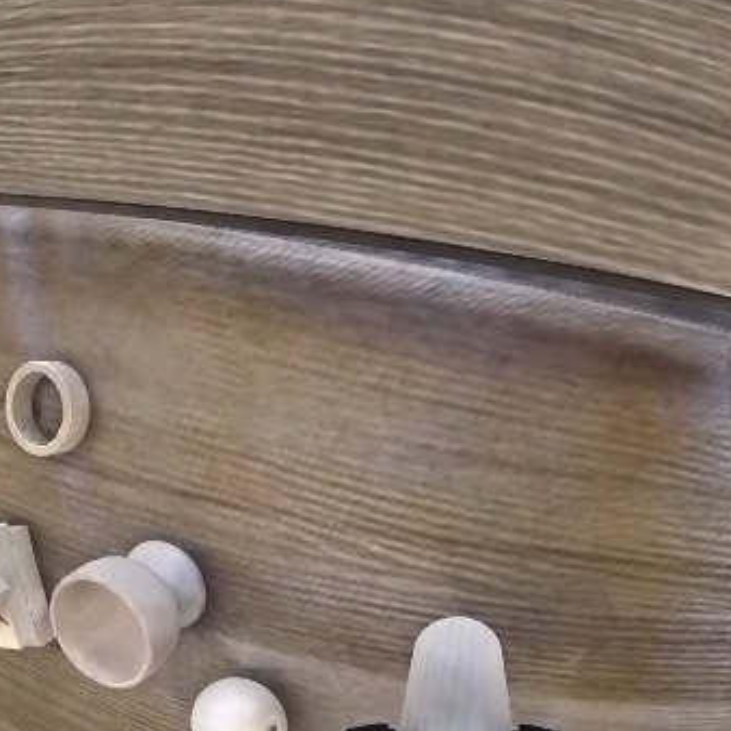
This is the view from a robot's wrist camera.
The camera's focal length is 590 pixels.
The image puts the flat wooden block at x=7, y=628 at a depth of 230 mm.
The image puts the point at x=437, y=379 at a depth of 227 mm.
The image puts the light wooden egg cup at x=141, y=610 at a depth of 188 mm.
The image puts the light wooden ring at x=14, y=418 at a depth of 244 mm.
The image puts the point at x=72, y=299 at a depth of 255 mm.
